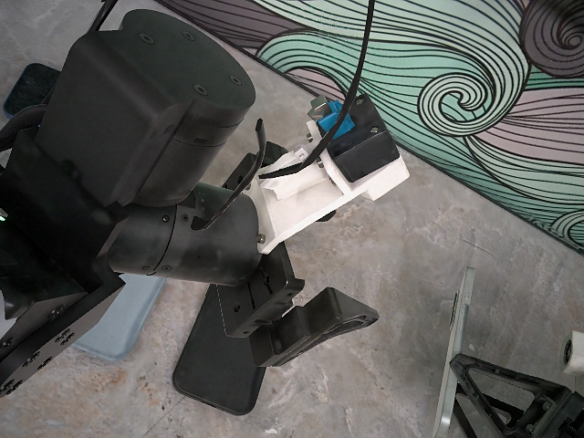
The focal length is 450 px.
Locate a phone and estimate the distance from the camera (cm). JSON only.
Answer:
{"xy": [462, 301], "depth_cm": 38.3}

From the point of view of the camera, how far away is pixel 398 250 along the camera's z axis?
1.788 ft

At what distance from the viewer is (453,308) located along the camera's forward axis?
441mm

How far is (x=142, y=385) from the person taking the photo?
355mm

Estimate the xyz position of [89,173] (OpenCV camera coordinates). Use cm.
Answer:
(-7.3, -1.6, 16.1)

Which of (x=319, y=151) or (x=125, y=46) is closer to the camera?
(x=125, y=46)

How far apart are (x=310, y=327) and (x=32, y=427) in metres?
0.219

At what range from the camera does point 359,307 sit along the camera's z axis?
27.5 cm

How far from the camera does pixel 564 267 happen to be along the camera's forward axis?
2.232 ft

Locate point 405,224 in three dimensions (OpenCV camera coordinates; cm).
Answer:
(14.6, 0.6, 57.2)

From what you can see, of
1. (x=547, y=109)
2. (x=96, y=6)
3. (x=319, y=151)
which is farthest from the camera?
(x=547, y=109)

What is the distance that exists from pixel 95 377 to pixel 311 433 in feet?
0.622

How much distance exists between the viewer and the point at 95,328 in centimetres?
34.9

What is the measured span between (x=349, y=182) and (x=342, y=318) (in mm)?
74

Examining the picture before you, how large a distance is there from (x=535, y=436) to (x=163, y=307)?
11.73 inches

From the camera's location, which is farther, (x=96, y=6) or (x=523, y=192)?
(x=523, y=192)

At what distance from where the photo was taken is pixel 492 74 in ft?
1.882

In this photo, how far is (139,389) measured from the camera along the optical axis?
0.352 m
